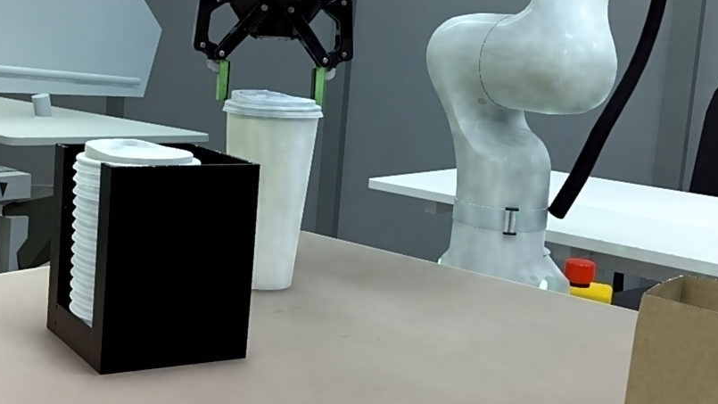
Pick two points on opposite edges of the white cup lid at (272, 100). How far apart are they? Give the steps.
Actual size ≈ 7.6 cm
Edge pixels: (232, 97), (315, 104)
Size in pixels = √((315 − 232)² + (104 − 97)²) = 83 px
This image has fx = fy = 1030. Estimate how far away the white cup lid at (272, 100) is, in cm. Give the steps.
Distance from the camera = focal length × actual size ÷ size in pixels = 1030 × 7.6 ÷ 83 = 94.3 cm
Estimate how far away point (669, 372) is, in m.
0.52
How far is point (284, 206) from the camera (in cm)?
92.1
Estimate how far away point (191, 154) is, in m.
0.74
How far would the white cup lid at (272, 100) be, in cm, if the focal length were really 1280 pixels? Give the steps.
Distance from the camera = focal length × actual size ÷ size in pixels = 1280 × 7.6 ÷ 83 = 117.2 cm
